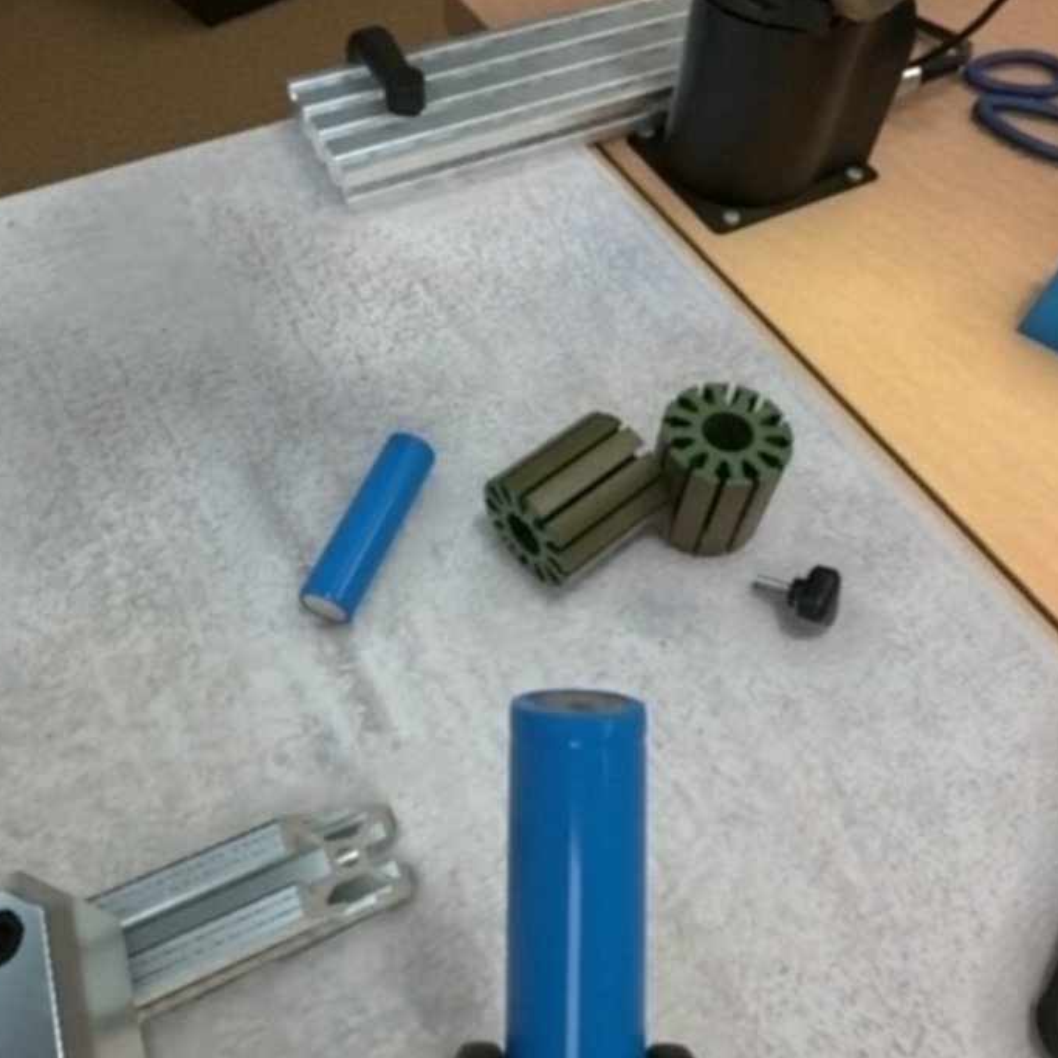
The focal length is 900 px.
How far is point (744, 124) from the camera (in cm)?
37.2
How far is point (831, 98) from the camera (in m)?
0.369
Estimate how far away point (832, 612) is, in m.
0.272
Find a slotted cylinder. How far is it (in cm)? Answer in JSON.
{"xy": [739, 482], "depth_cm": 26.1}
